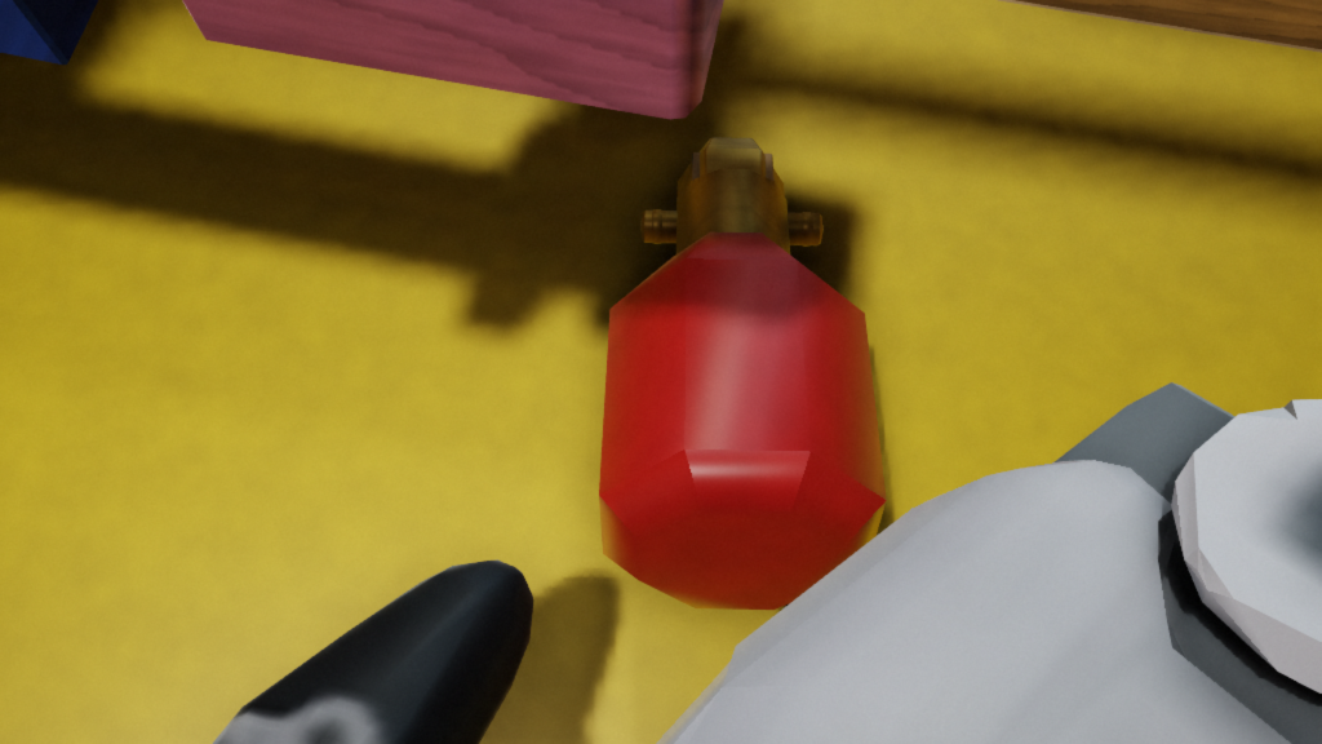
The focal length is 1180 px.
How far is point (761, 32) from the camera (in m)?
0.166
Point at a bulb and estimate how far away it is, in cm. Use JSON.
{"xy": [737, 437], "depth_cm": 10.9}
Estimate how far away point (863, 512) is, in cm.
11.3
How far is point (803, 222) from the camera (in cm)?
14.3
